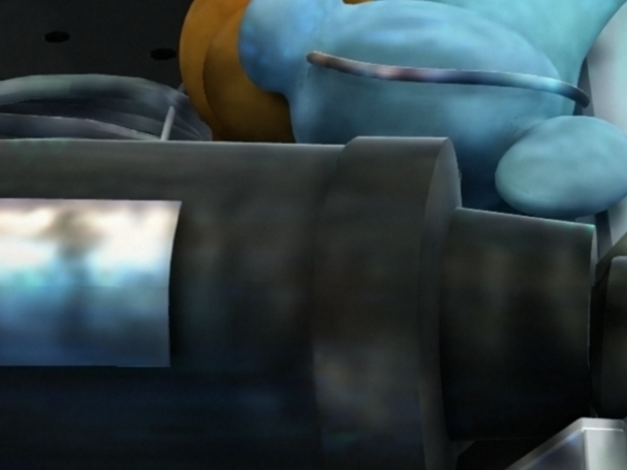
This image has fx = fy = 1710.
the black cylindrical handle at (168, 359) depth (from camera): 19.0 cm.
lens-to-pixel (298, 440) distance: 19.5 cm.
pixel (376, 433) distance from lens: 19.1 cm.
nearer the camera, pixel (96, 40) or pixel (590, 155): Pixel (590, 155).
